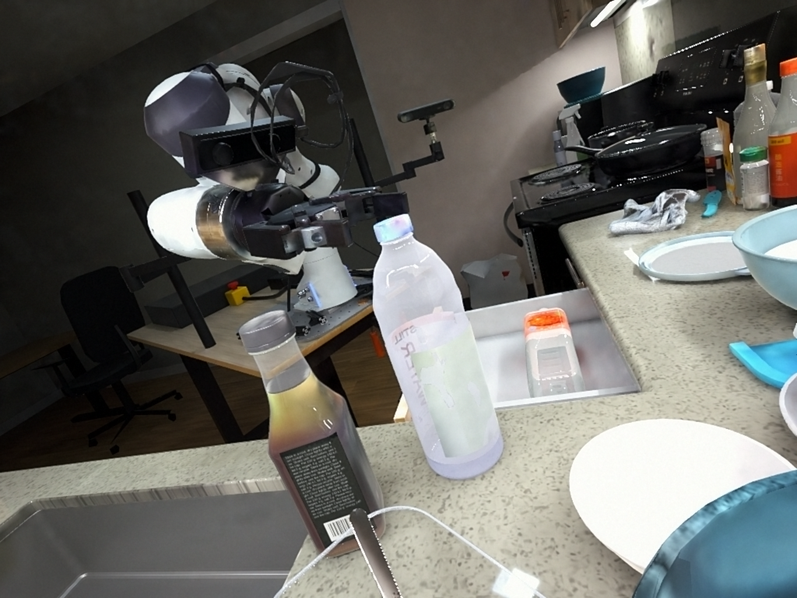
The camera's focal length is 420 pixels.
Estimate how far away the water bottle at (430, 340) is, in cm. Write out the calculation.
Actual size: about 23.5 cm
Opposite edges: (396, 238), (475, 476)
Apparent size = sqrt((475 - 396)^2 + (476 - 238)^2) = 251 px
Distance = focal length * actual size / apparent size = 420 * 23.5 / 251 = 39.3 cm
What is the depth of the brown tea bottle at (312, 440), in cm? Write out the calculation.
Actual size: about 7.5 cm
Opposite edges: (271, 459), (354, 423)
Apparent size = sqrt((354 - 271)^2 + (459 - 423)^2) = 90 px
Distance = focal length * actual size / apparent size = 420 * 7.5 / 90 = 35.0 cm
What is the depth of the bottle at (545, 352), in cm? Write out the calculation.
Actual size: about 7.5 cm
Opposite edges: (525, 355), (575, 349)
Apparent size = sqrt((575 - 525)^2 + (355 - 349)^2) = 50 px
Distance = focal length * actual size / apparent size = 420 * 7.5 / 50 = 63.0 cm
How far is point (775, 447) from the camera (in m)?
0.34
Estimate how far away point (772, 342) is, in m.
0.45
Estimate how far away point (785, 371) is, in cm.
40.3
